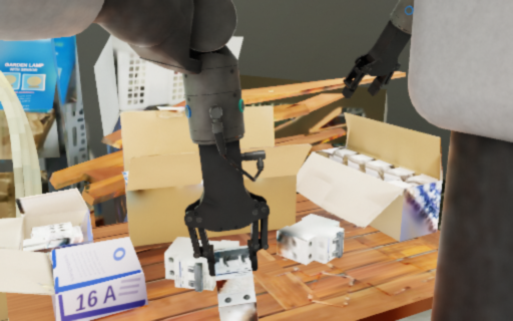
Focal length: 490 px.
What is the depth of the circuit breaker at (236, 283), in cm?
51.6
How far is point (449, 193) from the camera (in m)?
0.414
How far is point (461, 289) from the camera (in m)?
0.404
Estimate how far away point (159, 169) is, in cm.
70.7
